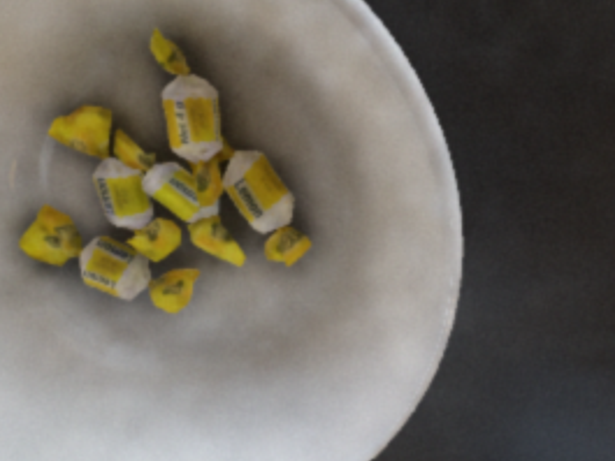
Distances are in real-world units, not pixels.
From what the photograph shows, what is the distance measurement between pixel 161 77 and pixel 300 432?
118 millimetres

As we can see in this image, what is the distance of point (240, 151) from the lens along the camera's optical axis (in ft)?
0.65

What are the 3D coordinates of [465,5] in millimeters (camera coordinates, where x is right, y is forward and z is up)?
(48, 195, 68)

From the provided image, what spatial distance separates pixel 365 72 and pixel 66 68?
103mm

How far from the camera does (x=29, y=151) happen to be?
0.20m

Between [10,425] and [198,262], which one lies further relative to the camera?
[198,262]

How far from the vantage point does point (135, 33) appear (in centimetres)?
19.1

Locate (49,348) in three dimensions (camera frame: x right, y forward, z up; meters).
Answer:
(-0.087, 0.204, -0.040)

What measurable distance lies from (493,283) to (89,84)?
0.15m

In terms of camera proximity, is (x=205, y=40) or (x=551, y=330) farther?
(x=551, y=330)

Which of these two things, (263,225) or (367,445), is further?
(263,225)

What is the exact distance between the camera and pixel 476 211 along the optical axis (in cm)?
21.1

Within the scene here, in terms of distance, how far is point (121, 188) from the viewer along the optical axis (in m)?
0.20

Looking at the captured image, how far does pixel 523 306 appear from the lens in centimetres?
21.9

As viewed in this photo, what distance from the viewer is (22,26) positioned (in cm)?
17.4

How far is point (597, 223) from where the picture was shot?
21.0 centimetres

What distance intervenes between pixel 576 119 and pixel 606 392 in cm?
10.5
